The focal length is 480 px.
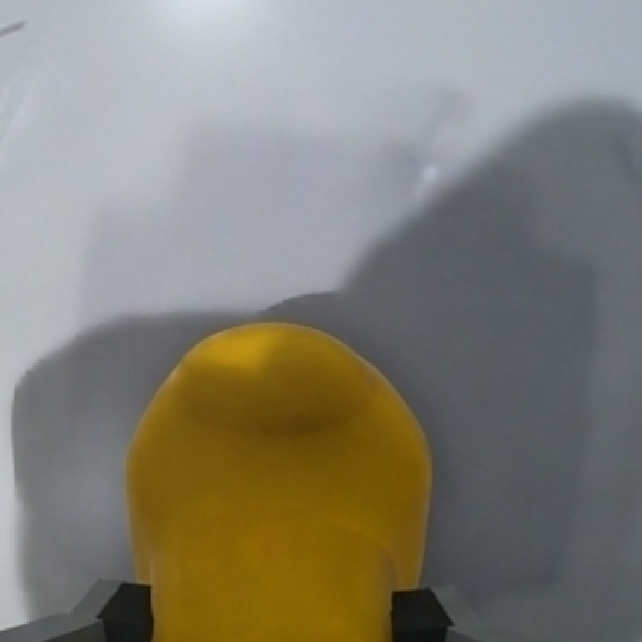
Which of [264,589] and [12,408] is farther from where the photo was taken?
[12,408]

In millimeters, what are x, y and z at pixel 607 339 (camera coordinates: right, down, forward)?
(88, 4, 130)

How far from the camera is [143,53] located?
0.124 metres

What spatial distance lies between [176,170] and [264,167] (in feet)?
0.077

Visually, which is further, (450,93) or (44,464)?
(450,93)

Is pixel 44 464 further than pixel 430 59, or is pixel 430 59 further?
pixel 430 59

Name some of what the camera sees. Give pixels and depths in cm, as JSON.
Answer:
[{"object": "yellow duck toy", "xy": [282, 573], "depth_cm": 6.2}]

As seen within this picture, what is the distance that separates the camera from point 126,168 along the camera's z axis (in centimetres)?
12.0

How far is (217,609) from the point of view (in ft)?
0.187

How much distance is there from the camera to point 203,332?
11.9 cm

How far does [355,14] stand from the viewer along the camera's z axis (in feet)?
0.430

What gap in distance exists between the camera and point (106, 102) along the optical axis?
121mm

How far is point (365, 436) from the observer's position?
3.29 inches

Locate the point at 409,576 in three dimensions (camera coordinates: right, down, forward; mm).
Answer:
(20, 54, 91)

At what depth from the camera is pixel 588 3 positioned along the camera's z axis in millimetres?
143

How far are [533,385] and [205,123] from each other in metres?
0.116

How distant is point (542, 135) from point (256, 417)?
0.404ft

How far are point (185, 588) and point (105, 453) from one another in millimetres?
63
